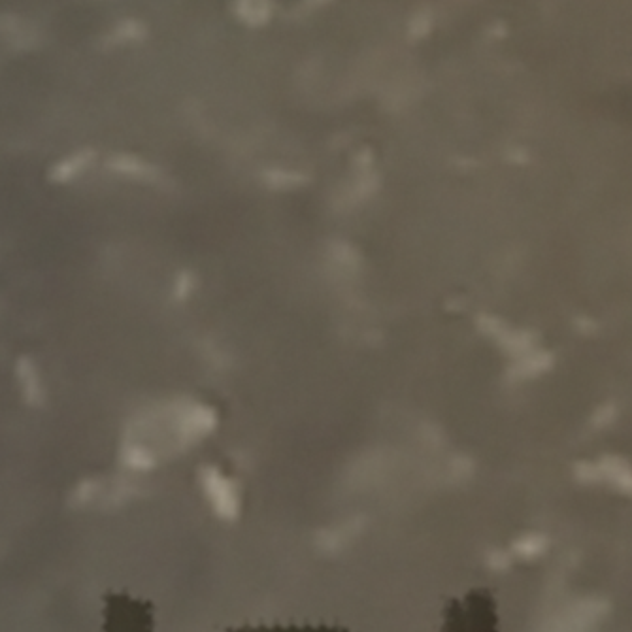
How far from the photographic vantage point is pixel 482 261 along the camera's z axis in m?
0.169

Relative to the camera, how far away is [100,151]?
0.171m

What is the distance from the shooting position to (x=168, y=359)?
16.6cm

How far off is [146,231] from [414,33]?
37 millimetres

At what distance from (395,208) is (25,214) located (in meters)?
0.040

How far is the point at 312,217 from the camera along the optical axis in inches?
6.69

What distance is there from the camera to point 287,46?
0.174 m

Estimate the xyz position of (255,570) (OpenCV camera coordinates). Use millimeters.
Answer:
(-6, 26, 161)

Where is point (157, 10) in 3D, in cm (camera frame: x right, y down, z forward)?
(-1.7, -3.4, 17.5)

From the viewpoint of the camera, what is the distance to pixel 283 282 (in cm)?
16.8

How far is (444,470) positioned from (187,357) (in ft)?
0.096

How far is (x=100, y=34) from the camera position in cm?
17.4

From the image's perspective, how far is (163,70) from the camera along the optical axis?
0.173 m

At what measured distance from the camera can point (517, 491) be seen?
0.164 meters

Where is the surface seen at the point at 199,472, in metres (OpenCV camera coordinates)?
(-0.012, 0.016, 0.164)
